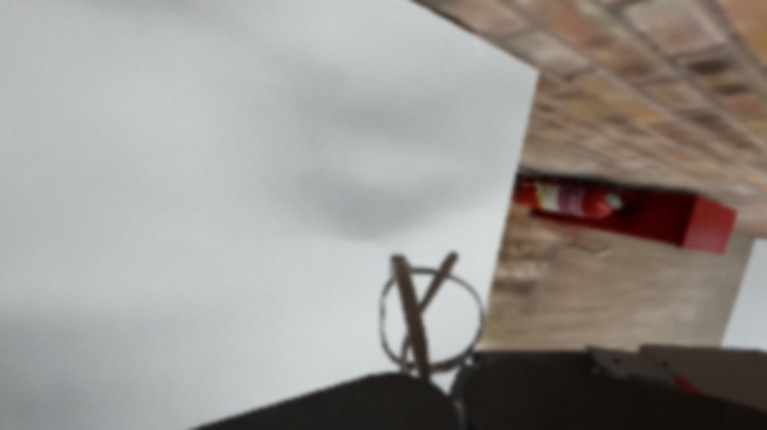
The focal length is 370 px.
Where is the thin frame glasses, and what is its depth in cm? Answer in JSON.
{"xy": [418, 320], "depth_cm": 13.1}
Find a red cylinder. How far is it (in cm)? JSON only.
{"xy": [589, 197], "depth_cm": 138.0}
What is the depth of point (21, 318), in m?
0.24
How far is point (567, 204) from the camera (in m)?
1.46
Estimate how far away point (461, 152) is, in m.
0.41
